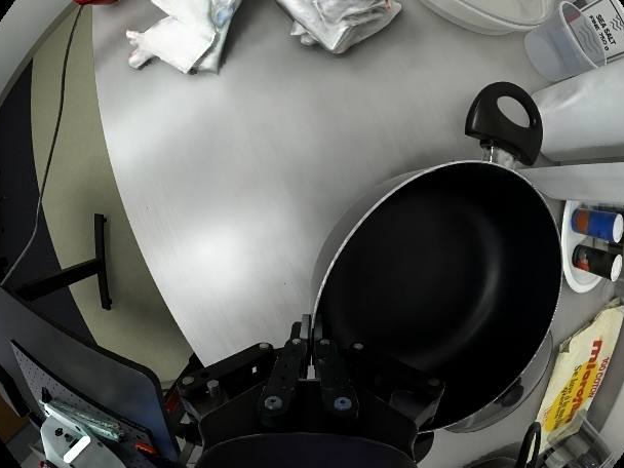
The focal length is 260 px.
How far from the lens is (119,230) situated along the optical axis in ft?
4.12

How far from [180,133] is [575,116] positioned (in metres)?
0.47

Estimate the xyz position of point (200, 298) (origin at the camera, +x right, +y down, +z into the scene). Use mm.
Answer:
(-141, 81, 304)

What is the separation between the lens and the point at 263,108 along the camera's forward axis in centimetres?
26.7

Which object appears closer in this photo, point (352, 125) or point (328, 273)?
point (328, 273)

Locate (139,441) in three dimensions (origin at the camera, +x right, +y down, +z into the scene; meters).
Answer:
(-0.297, 0.355, 0.275)

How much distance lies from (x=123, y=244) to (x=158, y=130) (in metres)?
1.37

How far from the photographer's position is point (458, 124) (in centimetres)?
26.1

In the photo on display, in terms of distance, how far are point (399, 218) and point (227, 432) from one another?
0.786 feet

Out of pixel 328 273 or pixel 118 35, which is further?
pixel 118 35

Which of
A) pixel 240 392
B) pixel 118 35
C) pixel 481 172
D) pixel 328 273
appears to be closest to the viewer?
pixel 240 392

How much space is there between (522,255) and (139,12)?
2.071 ft

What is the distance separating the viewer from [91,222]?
125.7cm

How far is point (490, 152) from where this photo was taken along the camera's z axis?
0.16m

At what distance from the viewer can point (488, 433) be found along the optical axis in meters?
0.34

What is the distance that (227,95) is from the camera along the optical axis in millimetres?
265

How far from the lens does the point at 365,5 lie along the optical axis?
197mm
